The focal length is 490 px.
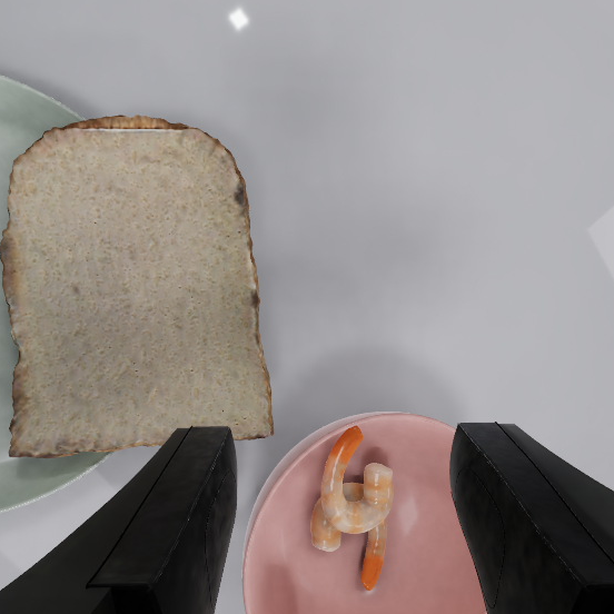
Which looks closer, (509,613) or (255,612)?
(509,613)

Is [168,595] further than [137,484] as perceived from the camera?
No

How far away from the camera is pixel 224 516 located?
97 mm

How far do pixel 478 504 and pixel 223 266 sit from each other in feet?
0.49

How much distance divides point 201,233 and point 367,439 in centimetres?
13.5

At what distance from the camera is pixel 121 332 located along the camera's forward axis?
0.669 ft

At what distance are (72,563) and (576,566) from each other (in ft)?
0.23

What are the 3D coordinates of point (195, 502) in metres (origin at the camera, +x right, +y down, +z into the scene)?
(-0.019, 0.034, 0.084)

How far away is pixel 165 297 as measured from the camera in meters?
0.21

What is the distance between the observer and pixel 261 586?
8.77 inches

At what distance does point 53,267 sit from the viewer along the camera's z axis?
0.667ft

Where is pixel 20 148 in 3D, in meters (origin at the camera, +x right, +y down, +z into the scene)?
(-0.124, -0.068, 0.223)

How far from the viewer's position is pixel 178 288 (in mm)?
208

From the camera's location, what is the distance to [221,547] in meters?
0.10

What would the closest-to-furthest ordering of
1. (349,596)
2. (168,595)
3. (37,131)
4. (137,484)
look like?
(168,595) < (137,484) < (37,131) < (349,596)

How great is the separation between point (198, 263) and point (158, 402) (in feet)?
0.20

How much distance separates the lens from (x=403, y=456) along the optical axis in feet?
0.86
